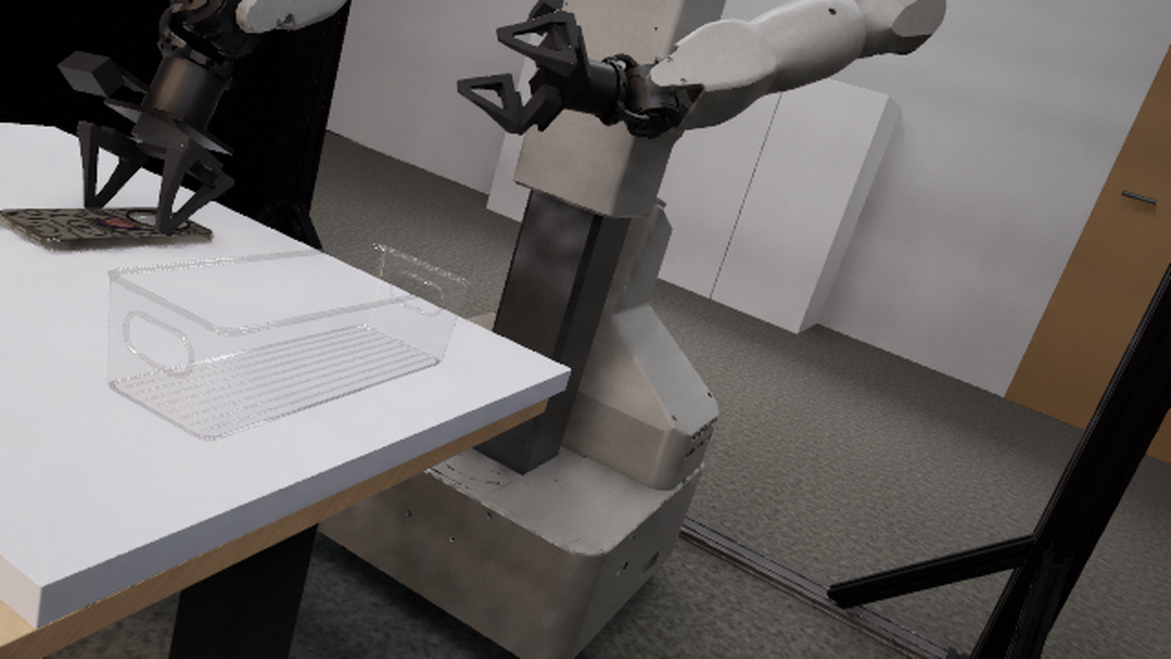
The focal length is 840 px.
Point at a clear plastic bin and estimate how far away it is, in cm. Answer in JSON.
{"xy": [310, 337], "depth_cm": 52.4}
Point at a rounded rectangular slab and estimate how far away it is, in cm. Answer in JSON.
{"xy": [83, 233], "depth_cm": 71.6}
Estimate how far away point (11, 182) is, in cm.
82.3
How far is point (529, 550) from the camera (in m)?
1.140
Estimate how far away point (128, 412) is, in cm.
49.1
